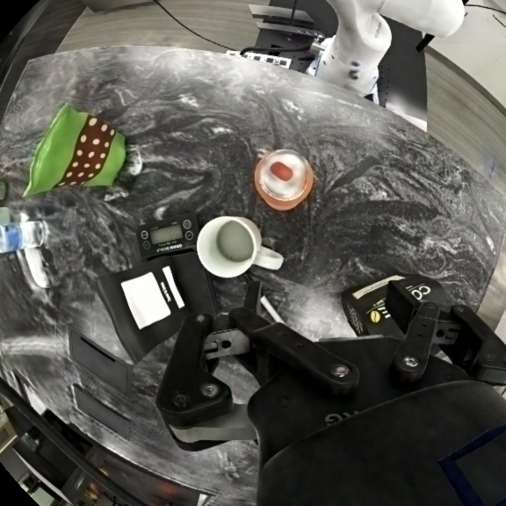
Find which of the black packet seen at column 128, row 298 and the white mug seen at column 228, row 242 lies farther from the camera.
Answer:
the white mug
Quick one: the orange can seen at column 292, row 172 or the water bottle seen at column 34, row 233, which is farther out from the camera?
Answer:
the water bottle
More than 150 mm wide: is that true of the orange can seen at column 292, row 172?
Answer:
no
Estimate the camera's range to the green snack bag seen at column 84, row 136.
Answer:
about 265 mm
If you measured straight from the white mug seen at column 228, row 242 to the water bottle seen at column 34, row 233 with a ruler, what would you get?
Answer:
about 526 mm
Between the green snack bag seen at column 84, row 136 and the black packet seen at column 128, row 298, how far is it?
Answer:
about 272 mm
